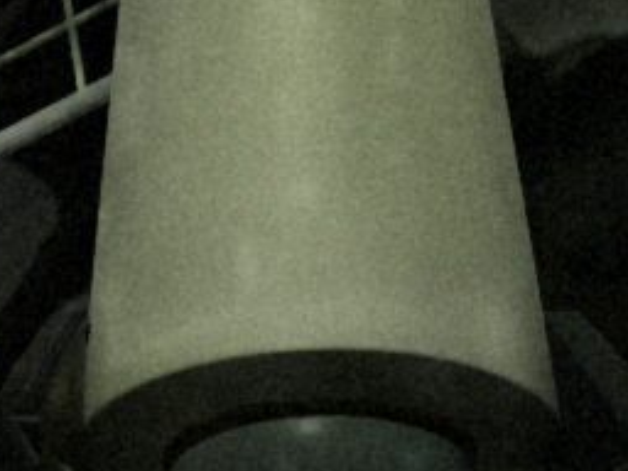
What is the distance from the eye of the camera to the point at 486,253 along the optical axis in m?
0.14

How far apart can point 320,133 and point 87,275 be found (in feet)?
1.04

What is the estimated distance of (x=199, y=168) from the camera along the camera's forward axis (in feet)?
0.45

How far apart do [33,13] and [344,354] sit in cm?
42.4

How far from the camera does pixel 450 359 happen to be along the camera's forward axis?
0.12 meters

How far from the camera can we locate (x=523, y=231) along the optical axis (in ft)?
0.49

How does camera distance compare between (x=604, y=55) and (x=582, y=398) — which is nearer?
(x=582, y=398)

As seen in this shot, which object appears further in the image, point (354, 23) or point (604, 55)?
point (604, 55)

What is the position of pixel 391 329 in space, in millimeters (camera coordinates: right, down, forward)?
(8, 10, 123)

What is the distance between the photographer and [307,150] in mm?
136

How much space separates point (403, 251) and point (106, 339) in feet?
0.12

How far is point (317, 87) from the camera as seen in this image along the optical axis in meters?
0.14

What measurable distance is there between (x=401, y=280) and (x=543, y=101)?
0.31m

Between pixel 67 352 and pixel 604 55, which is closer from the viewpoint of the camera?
pixel 67 352

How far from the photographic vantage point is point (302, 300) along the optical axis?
0.12 metres

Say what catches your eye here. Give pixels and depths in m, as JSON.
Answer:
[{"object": "white lint roller", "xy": [266, 300], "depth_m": 0.125}]

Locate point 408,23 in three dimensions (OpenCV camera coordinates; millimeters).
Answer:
(13, -29, 151)

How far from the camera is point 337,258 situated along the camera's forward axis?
0.13m
